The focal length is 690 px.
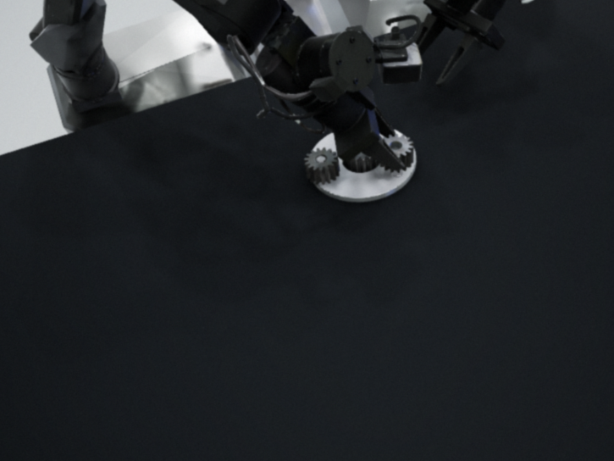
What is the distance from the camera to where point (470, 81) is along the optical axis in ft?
3.172

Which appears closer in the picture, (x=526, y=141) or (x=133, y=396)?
(x=133, y=396)

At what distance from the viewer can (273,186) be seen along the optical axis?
2.884 ft

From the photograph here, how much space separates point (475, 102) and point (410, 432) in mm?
485

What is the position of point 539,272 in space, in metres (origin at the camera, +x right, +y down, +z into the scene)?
(0.247, 0.045, 0.736)

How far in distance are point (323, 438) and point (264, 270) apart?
0.217 meters

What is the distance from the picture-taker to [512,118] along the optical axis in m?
0.904

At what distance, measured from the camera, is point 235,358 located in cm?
71.6

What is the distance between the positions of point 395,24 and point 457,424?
751mm

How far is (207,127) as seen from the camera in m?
0.978

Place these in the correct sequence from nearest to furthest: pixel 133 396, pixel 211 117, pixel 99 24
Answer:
pixel 133 396 → pixel 99 24 → pixel 211 117

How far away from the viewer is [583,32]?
3.305 feet

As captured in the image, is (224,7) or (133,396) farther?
(133,396)

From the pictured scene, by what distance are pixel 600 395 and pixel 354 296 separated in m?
0.260

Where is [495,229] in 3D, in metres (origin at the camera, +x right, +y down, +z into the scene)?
(0.213, -0.001, 0.783)

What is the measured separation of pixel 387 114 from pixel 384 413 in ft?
1.450

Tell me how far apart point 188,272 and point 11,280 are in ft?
0.717

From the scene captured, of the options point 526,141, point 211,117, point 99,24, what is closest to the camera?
point 526,141

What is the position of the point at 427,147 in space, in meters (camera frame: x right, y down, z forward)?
(0.155, -0.107, 0.890)

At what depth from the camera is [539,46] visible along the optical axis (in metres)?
1.000

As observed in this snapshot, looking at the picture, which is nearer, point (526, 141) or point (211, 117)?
point (526, 141)

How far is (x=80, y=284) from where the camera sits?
2.668 ft

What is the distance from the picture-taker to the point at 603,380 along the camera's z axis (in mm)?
644
